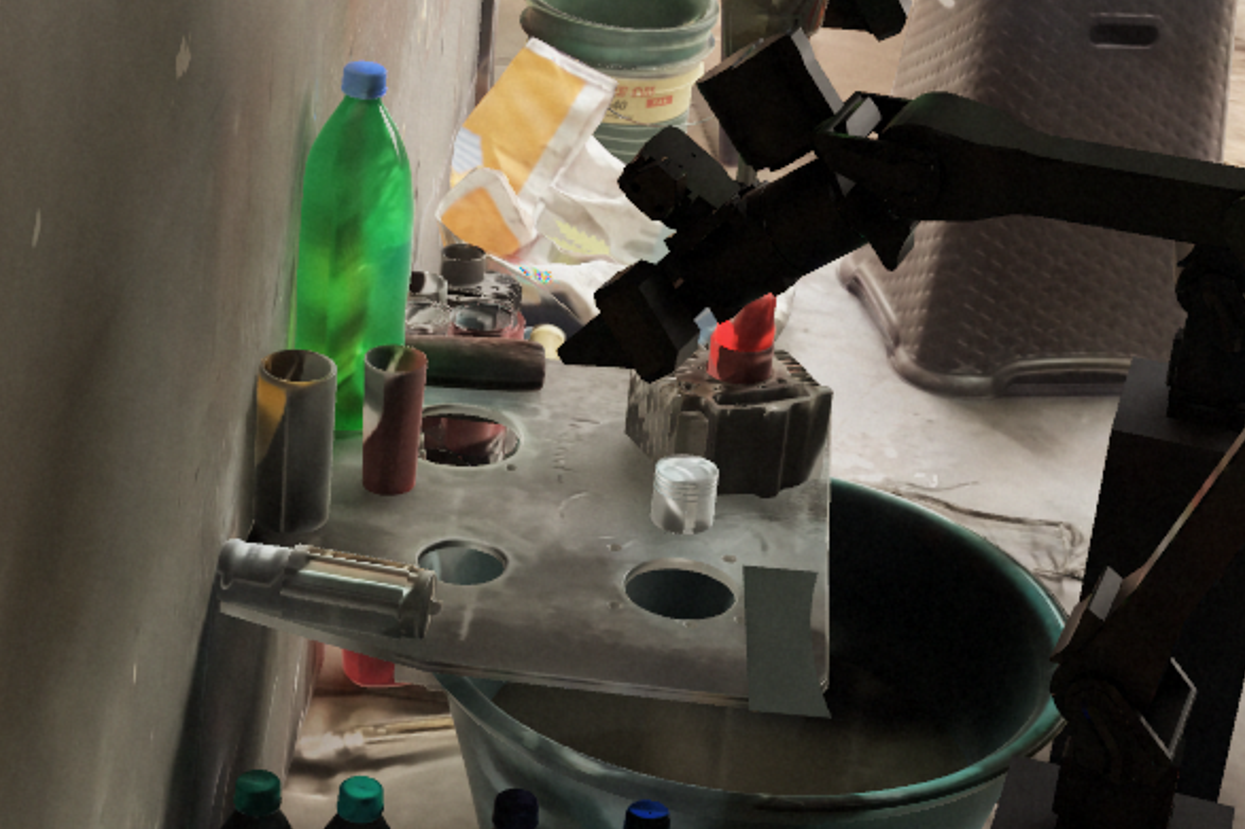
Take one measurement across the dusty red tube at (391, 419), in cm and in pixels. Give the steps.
Physical span ≈ 10.8 cm
Endpoints: (386, 496), (397, 345)
Span in the image = √((397 − 386)² + (496 − 345)²) = 151 px
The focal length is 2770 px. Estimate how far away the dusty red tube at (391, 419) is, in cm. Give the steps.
Distance from the camera = focal length × physical span / span in the image = 2770 × 10.8 / 151 = 198.1 cm
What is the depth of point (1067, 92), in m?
2.90
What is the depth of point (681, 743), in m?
2.12
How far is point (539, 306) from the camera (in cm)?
286.3
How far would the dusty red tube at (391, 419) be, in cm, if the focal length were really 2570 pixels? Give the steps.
Distance from the camera = focal length × physical span / span in the image = 2570 × 10.8 / 151 = 183.8 cm
